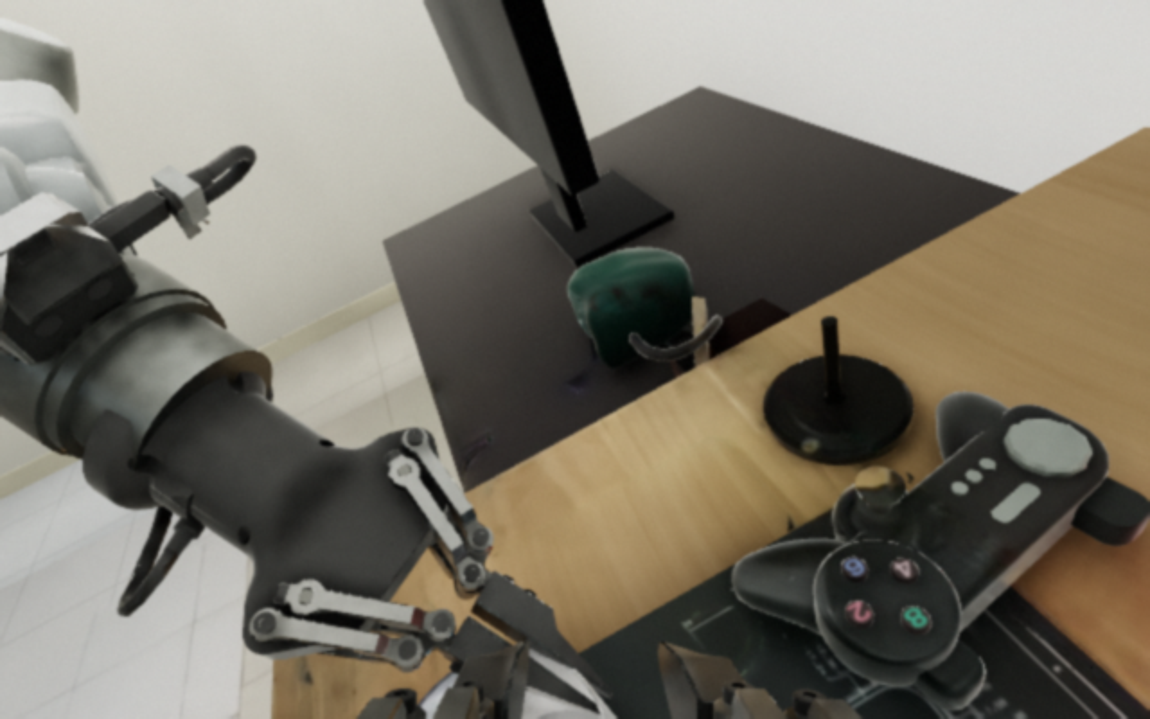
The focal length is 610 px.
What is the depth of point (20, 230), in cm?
17.9
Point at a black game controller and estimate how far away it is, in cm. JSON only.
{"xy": [947, 527], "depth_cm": 24.8}
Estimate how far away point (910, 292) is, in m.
0.413
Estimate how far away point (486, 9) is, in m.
0.504
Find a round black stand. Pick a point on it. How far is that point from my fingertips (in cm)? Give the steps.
Where the fingertips would meet: pixel (593, 652), depth ≈ 18.4 cm
Round black stand: pixel (866, 403), depth ≈ 34.4 cm
Forward = object depth - fingertip depth = 34.4 - 18.4 = 16.0 cm
Right of the fingertips ≈ 16.0 cm
Down from the fingertips ≈ -6.4 cm
Straight-line distance = √(forward² + right² + down²) = √(16.0² + 16.0² + (-6.4)²) = 23.5 cm
